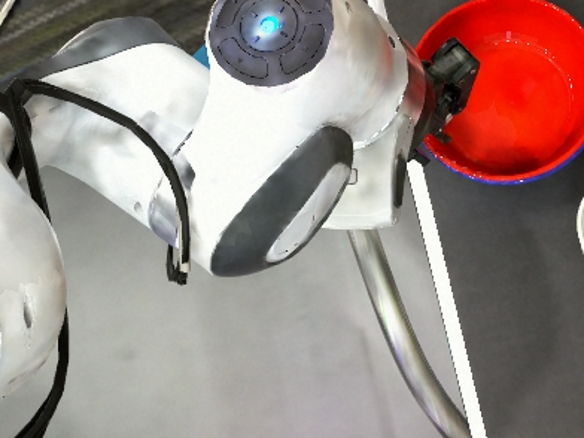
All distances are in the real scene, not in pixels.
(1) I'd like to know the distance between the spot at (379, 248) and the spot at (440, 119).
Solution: Approximately 0.2 m
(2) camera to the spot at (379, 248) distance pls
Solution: Approximately 1.6 m
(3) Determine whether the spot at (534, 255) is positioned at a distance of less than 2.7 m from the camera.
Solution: Yes
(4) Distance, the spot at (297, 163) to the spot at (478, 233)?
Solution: Approximately 0.4 m
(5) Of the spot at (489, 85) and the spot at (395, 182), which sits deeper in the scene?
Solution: The spot at (489, 85)
